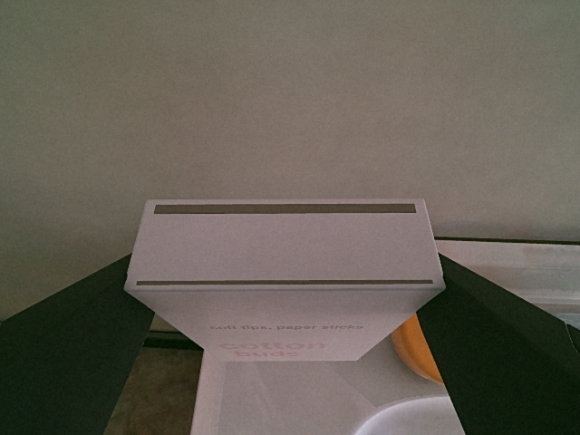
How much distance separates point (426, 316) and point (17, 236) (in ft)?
1.12

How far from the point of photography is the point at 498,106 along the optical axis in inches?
4.82

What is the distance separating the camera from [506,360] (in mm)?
49

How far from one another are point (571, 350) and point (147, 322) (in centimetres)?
8.2

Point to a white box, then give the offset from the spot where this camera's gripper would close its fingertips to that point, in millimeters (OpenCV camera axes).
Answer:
(366, 273), offset (18, -1, -19)

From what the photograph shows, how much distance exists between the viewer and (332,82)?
0.12 metres

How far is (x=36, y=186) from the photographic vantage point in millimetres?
191

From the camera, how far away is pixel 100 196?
0.650ft

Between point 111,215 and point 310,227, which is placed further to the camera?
point 111,215

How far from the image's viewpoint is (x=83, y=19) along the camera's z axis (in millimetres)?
98

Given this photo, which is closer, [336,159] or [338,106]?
[338,106]

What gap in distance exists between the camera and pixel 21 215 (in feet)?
0.76

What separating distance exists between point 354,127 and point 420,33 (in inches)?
1.75

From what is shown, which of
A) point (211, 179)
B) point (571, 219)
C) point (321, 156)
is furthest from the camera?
point (571, 219)

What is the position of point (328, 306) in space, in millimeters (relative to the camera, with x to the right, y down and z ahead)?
(10, 22, 74)

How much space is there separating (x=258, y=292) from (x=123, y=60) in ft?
0.34

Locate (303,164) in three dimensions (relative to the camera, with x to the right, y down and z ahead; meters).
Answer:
(0.007, -0.029, 0.161)

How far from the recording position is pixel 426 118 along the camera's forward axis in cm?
12.9
